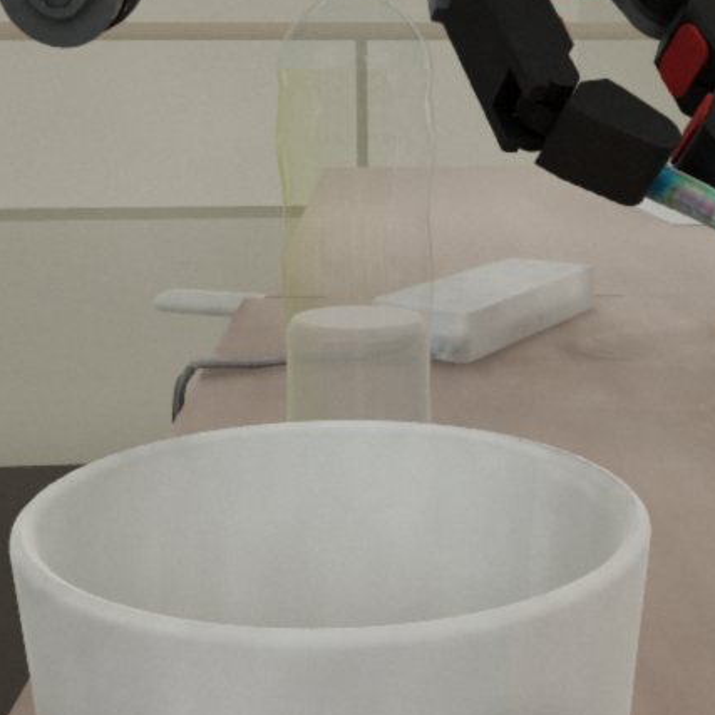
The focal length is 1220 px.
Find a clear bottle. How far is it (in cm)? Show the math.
Location: (369, 290)
Endpoints: (283, 195), (430, 195)
Span in the image = 430 - 283 = 147 px
Physical span ≈ 5.7 cm
Distance = focal length · physical span / span in the image = 1220 · 5.7 / 147 = 47.3 cm
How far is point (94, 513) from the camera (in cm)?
18.7
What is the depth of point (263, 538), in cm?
21.2
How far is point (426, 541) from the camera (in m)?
0.21
